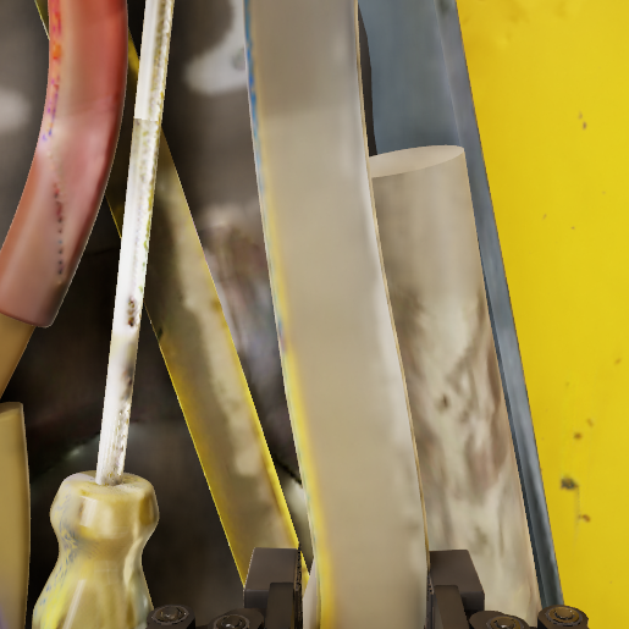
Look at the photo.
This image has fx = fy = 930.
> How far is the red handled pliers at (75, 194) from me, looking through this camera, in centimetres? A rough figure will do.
Maybe 20 cm.
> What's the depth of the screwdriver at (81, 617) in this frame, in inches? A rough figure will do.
Roughly 8 in from the viewpoint.
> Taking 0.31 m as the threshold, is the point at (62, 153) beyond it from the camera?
no
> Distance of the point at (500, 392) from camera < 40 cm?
yes
